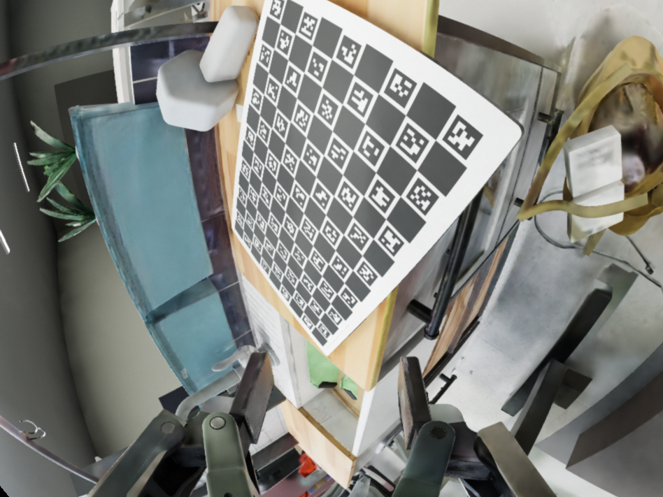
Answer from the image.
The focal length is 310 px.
1. How far sideways must you move the gripper to be aligned with the toy radish near (59, 166) (centimeters)? Roughly is fine. Say it as you would aloud.
Left: thirty centimetres.
2. How far sideways must you move the gripper to be aligned with the teal planter box near (155, 254) (centimeters)? Roughly is fine. Say it as you would aloud.
Left: twenty-three centimetres.
3. How far sideways must you move the gripper to be aligned with the spot at (102, 131) (centimeters)? Roughly is fine. Say it as you would aloud.
Left: twenty-three centimetres.
4. How far sideways must you move the gripper to be aligned with the gray faucet near (184, 405) (centimeters)? Roughly is fine. Say it as you would aloud.
Left: twenty-seven centimetres.
5. How far sideways must you move the gripper to be aligned with the light gray block (centimeters)? Roughly is fine. Say it as you would aloud.
Left: thirteen centimetres.
